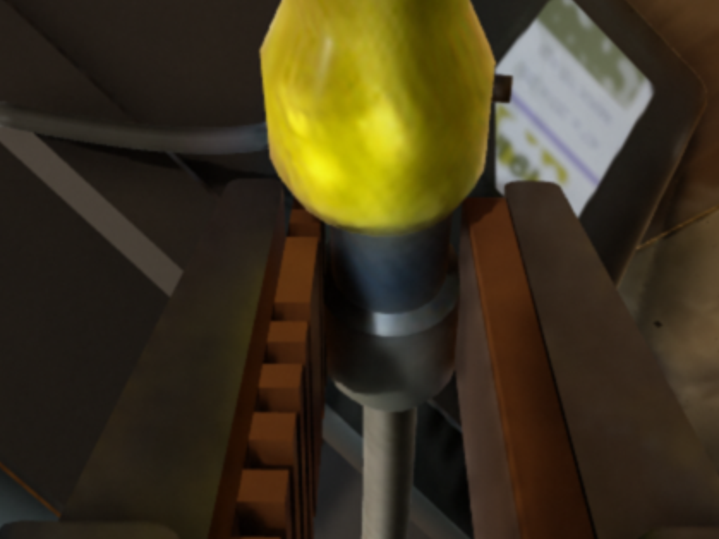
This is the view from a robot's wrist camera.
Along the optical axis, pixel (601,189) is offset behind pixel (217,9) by 1.7 inches.
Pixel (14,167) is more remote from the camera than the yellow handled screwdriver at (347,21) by 13.9 inches.
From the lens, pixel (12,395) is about 14.8 inches away.
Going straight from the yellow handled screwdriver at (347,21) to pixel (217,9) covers 7.5 inches.
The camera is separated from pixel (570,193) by 10.7 inches.
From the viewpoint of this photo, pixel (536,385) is 2.0 inches away.
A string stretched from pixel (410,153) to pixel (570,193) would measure 8.8 inches.
